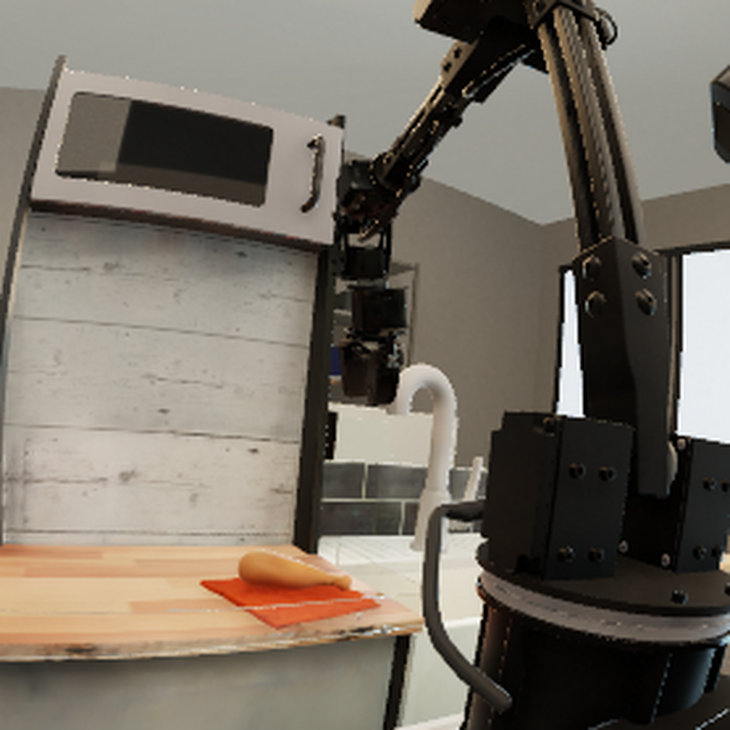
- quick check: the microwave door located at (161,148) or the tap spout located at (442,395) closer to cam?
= microwave door
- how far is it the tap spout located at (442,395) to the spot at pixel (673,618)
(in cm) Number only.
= 54.1
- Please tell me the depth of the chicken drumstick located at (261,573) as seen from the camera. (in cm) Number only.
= 39.9
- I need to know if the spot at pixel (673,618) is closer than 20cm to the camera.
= yes
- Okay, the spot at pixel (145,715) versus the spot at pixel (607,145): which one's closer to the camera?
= spot at pixel (607,145)
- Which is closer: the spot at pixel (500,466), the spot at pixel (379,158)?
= spot at pixel (500,466)
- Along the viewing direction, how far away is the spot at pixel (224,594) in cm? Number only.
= 40.0
